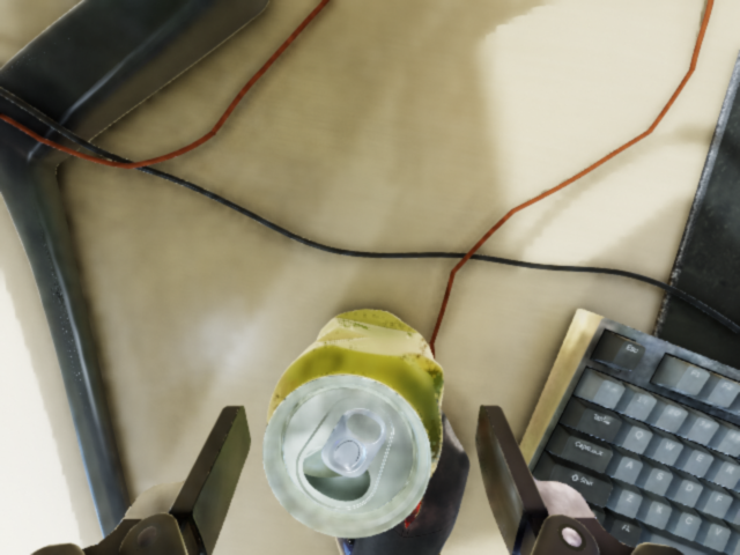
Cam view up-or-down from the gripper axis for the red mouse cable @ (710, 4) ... up
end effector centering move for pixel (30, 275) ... left 21.5 centimeters; up 1.4 centimeters
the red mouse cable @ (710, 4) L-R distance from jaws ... right 20.5 centimeters
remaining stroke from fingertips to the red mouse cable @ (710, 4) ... 14.4 centimeters
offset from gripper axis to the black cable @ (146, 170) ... left 12.8 centimeters; up 7.8 centimeters
